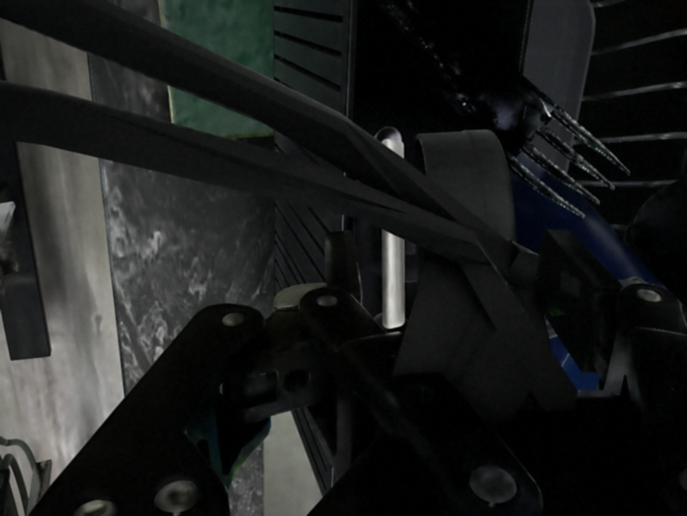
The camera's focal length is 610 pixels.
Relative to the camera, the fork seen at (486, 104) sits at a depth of 8 in.
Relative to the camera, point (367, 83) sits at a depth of 11 in.
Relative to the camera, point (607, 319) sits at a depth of 5 in.
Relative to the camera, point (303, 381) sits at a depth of 5 in.
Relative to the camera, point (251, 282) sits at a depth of 15 in.
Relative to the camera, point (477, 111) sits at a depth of 8 in.
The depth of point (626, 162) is 16 in.
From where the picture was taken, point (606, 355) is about 5 in away.
